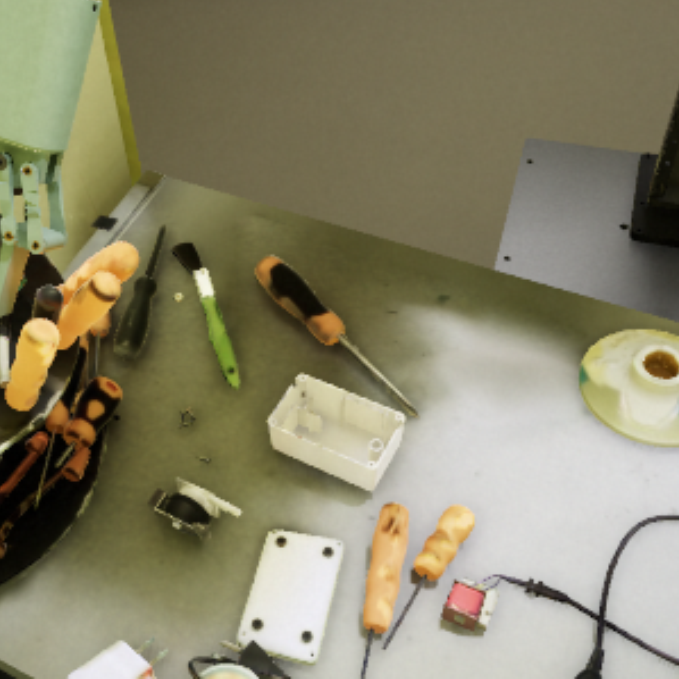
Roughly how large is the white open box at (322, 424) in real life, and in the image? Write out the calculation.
Physical size ≈ 9.6 cm
Edge pixels: (277, 404), (392, 455)
Size in pixels = √((392 - 277)² + (455 - 404)²) = 126 px
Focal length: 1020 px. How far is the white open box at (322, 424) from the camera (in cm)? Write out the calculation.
Depth = focal length · physical size / size in pixels = 1020 · 9.6 / 126 = 77.7 cm
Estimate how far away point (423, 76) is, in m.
2.452
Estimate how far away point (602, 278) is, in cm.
147.9
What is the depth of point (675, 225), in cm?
151.2
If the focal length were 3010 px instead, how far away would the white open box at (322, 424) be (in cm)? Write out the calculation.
Depth = focal length · physical size / size in pixels = 3010 · 9.6 / 126 = 229.3 cm
